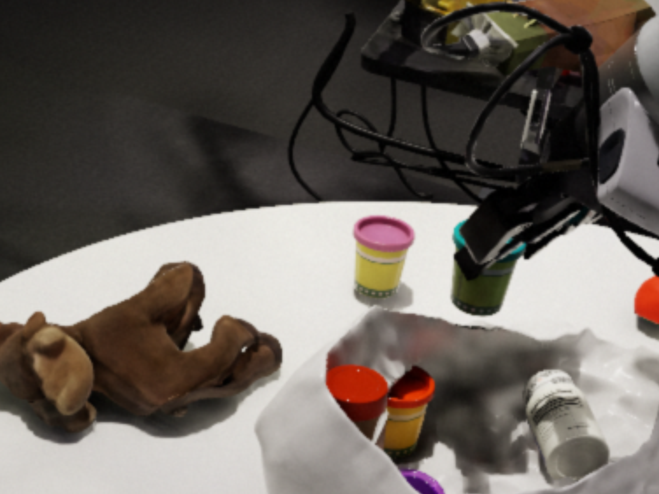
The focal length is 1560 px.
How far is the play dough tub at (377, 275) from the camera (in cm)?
129.4
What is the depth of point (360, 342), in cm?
103.9
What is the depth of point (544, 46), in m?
0.823
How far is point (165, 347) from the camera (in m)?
1.110
